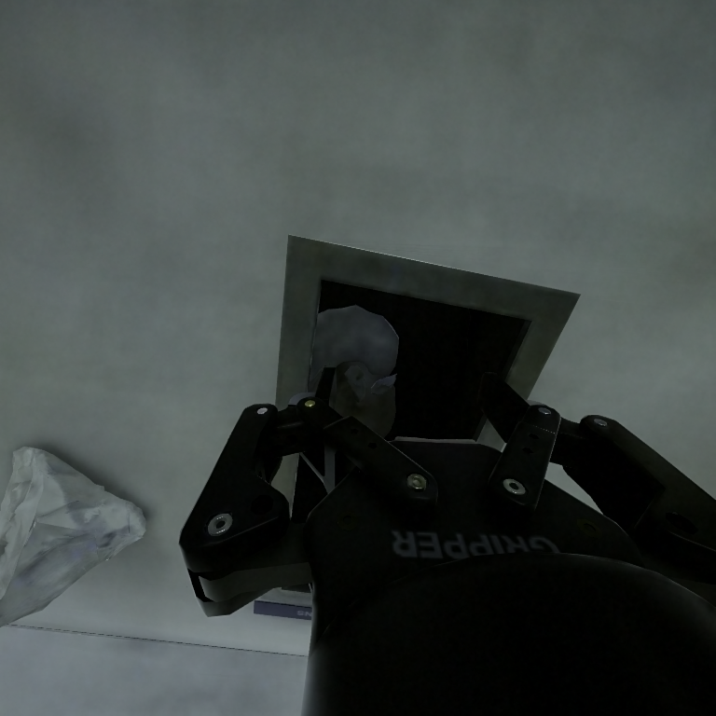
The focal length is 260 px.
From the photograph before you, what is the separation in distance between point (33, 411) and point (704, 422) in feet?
1.55

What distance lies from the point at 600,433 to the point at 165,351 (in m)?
0.23

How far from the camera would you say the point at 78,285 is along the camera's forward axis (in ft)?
0.50

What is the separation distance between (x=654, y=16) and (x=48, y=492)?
1.323ft

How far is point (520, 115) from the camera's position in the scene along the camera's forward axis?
120 mm

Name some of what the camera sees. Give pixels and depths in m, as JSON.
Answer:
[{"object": "crumpled paper", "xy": [38, 514], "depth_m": 0.163}]

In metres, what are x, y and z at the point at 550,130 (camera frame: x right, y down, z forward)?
(0.089, -0.105, 0.122)

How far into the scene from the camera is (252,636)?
12.04 inches

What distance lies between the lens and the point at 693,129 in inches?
4.75

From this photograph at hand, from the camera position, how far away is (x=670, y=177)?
12.8cm

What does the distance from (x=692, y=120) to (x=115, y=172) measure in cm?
27.3

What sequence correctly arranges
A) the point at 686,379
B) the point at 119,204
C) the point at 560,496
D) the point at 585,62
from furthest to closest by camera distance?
the point at 686,379
the point at 119,204
the point at 585,62
the point at 560,496

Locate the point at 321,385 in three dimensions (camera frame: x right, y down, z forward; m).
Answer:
(-0.019, 0.014, 0.133)

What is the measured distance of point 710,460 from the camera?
0.20m

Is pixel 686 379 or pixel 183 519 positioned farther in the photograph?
pixel 183 519

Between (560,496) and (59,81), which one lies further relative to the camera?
(59,81)

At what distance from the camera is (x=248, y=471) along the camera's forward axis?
78 millimetres

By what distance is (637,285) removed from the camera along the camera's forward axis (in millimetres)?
148
